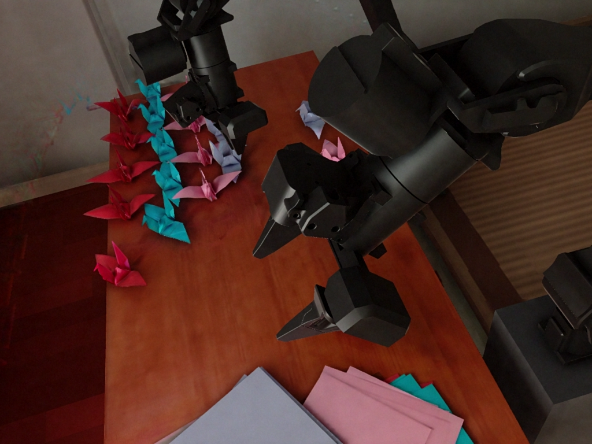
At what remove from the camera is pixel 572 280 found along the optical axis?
0.587 metres

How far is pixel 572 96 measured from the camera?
13.75 inches

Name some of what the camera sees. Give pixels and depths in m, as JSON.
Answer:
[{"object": "teal paper sheet", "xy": [425, 395], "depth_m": 0.659}, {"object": "teal origami crane", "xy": [158, 216], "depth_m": 0.916}, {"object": "red origami crane", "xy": [117, 207], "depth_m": 0.917}]

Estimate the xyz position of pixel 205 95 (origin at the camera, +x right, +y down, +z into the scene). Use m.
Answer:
(-0.130, -0.181, 0.775)

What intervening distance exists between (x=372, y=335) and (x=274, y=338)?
391 millimetres

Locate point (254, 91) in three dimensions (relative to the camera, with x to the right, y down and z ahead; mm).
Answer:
(-90, -282, 1168)

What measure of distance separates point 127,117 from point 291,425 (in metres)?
0.769

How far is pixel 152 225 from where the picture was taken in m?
0.890

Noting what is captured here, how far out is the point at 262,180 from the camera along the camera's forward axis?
97.0 centimetres

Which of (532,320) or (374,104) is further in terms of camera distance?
(532,320)

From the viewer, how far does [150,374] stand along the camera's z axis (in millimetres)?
730

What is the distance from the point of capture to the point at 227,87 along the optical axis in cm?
78.6

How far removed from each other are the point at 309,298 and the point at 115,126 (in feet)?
2.030

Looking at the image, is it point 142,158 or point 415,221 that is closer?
point 415,221

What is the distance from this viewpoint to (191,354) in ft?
2.442

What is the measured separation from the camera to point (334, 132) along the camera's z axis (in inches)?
40.82

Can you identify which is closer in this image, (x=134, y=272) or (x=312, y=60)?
(x=134, y=272)

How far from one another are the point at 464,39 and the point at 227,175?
0.629 metres
